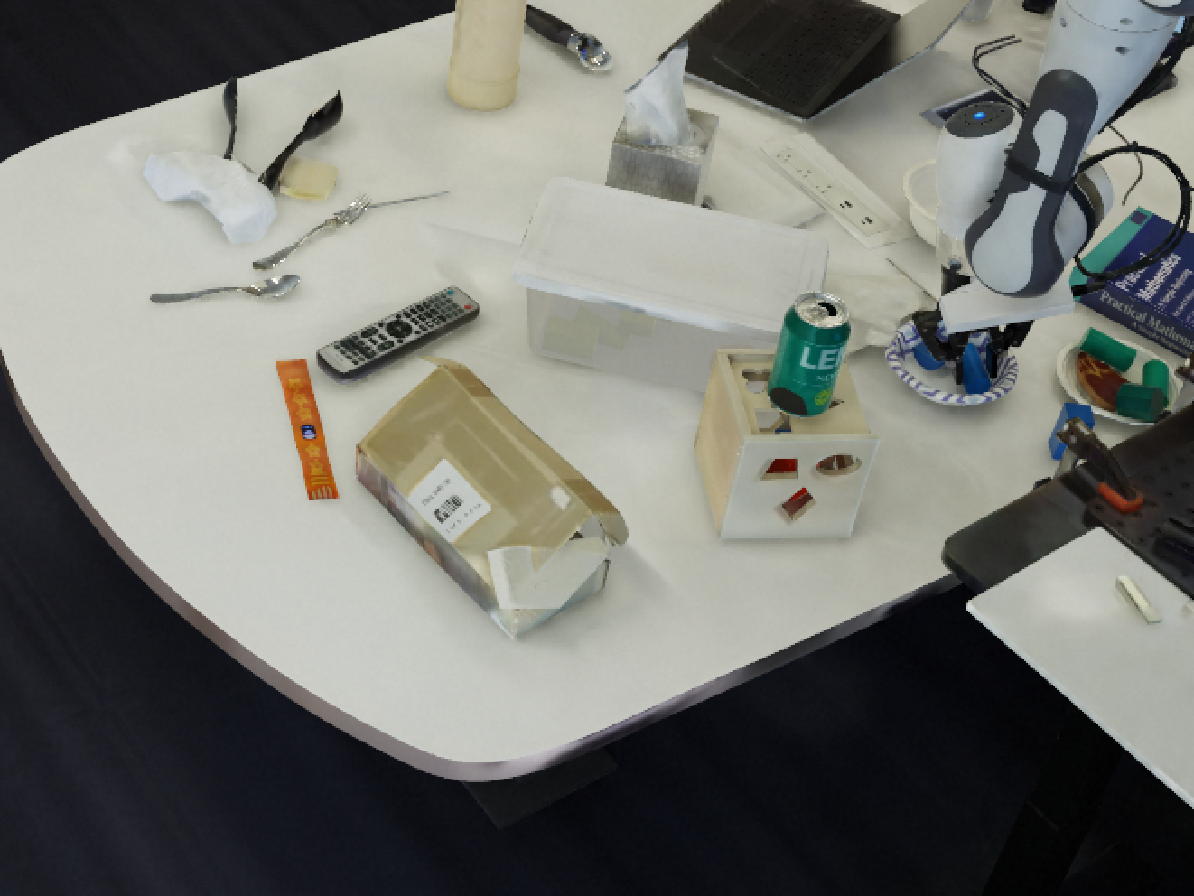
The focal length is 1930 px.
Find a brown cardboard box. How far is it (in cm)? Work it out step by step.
Location: (459, 503)
Edges: (395, 404), (588, 597)
Size in the image = sqrt((588 - 395)^2 + (597 - 404)^2) = 273 px
True size ≈ 27.6 cm
Depth = focal length * true size / size in the image = 1930 * 27.6 / 273 = 195.1 cm
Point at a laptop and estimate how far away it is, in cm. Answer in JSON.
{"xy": [795, 46], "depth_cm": 269.9}
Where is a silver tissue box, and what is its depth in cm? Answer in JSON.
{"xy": [642, 147], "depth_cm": 226.7}
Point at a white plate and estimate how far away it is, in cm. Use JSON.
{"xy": [1075, 392], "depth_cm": 219.8}
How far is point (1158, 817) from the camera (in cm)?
271.7
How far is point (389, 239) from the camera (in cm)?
229.8
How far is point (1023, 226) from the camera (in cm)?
185.5
